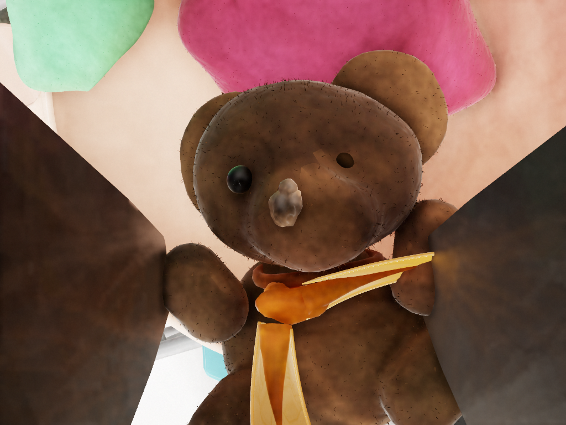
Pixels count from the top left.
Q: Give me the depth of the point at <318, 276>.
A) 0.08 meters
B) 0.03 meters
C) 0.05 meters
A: A)
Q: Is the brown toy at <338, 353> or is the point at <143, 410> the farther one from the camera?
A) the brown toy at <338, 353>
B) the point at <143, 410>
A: B)
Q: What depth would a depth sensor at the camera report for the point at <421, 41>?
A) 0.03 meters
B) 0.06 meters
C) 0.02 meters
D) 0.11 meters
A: D)
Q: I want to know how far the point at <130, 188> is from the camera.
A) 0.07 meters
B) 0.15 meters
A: B)
